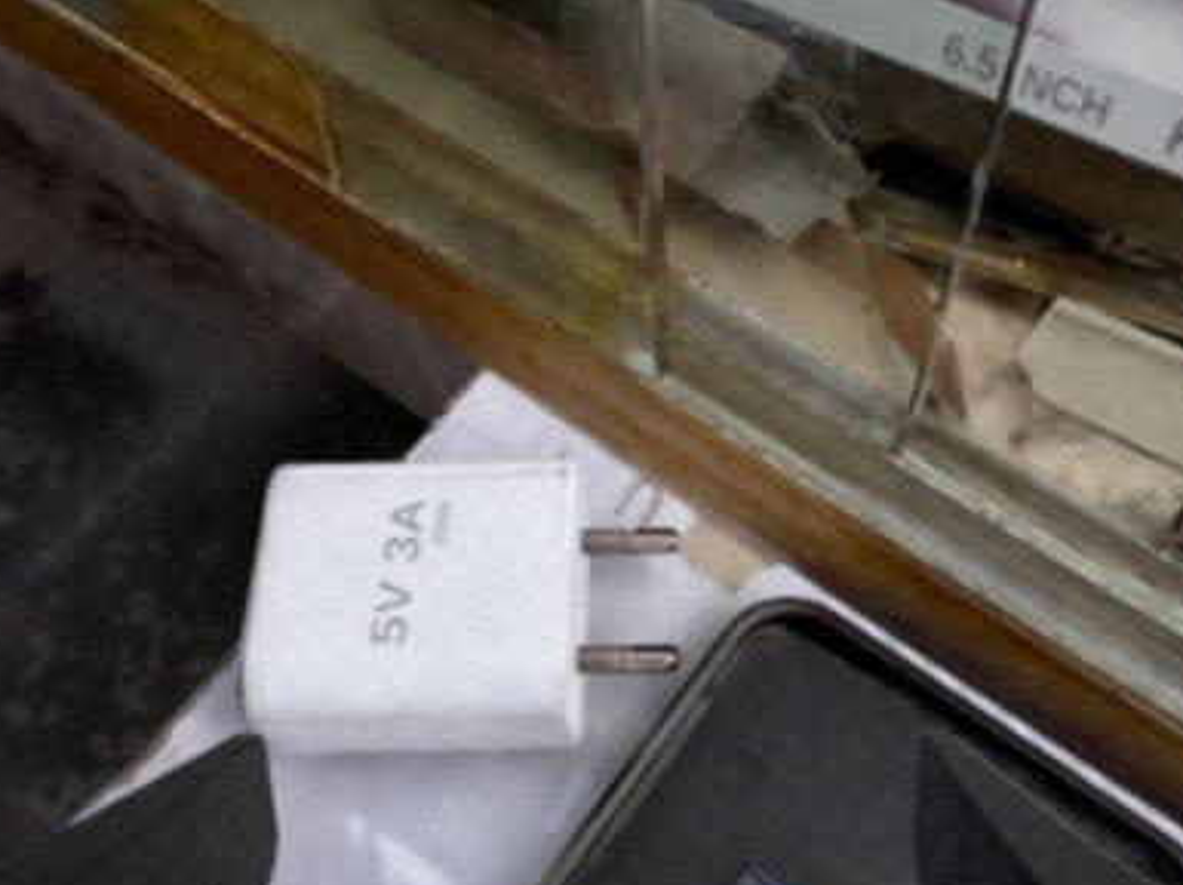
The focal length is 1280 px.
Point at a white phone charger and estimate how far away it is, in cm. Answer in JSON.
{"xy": [490, 606], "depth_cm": 18.2}
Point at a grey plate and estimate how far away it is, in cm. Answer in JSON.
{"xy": [1107, 354], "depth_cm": 21.0}
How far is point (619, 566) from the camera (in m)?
0.21
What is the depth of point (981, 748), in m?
0.20
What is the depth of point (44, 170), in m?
1.19
